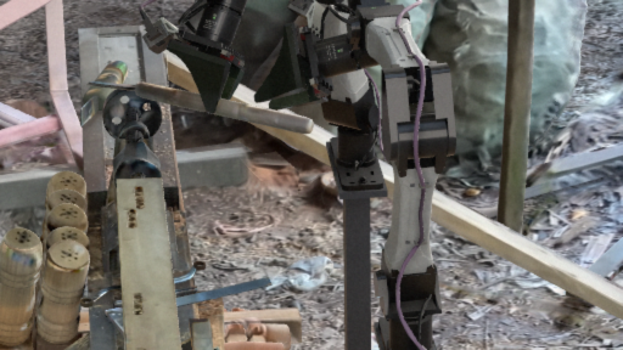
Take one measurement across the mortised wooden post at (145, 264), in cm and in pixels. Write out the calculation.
Real size ≈ 7.0 cm
Endpoints: (120, 265), (171, 263)
Size in the image = sqrt((171 - 120)^2 + (265 - 263)^2) = 51 px
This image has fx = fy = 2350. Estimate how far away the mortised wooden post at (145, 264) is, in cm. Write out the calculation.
Distance from the camera = focal length * real size / size in the image = 2350 * 7.0 / 51 = 322.5 cm
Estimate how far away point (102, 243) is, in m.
3.662
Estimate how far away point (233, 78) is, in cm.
352.1
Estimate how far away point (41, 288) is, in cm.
360.6
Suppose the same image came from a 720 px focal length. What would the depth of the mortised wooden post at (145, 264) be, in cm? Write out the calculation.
Distance from the camera = focal length * real size / size in the image = 720 * 7.0 / 51 = 98.8 cm
